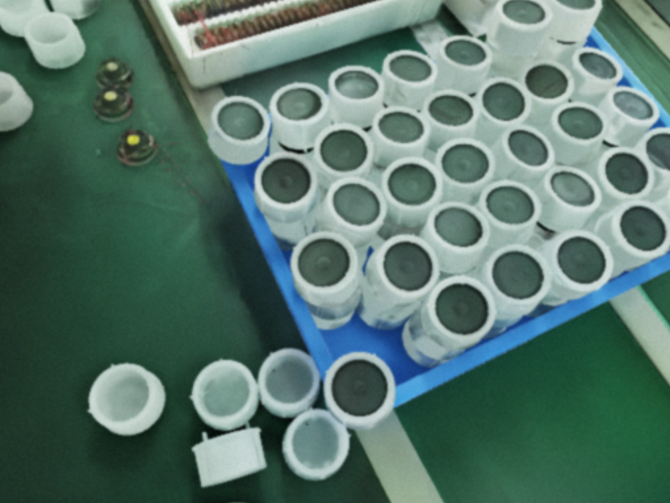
Less than 200 millimetres from the camera: is that where the white plastic cup @ column 239, row 449 is? Answer yes or no.
no
I'm trying to figure out if the spot at column 15, row 142 or the spot at column 32, row 451 is closer to the camera. Which?
spot at column 32, row 451
In this picture, how far from the camera is the spot at column 478, row 406? Measure in mm.
595
In this picture, how far from the camera is the spot at column 75, row 238? Measure in mm.
631
how far between the white plastic cup @ column 239, row 449 and the spot at column 24, row 219
Measure in mm.
381
For this image, determine the depth of the spot at column 457, row 88. Measure in mm.
641
